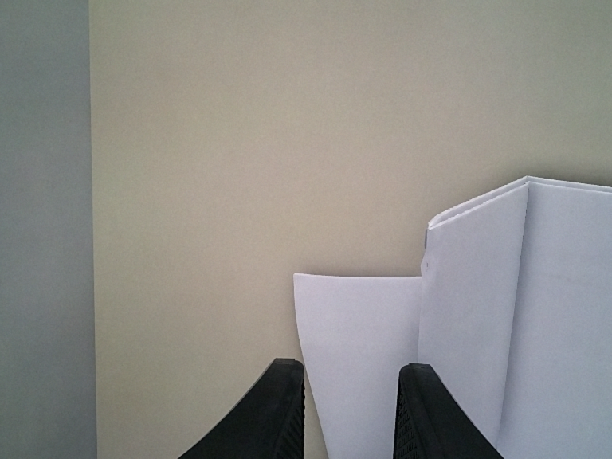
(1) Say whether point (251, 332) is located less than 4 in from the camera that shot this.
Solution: No.
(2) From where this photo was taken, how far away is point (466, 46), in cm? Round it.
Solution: Point (466, 46) sits about 16 cm away.
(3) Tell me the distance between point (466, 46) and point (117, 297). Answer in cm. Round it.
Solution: Best guess: 17 cm.
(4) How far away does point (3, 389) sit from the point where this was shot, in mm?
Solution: The depth is 231 mm.
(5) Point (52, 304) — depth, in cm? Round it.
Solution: It's 24 cm away.
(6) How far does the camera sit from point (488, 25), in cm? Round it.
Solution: About 16 cm from the camera.
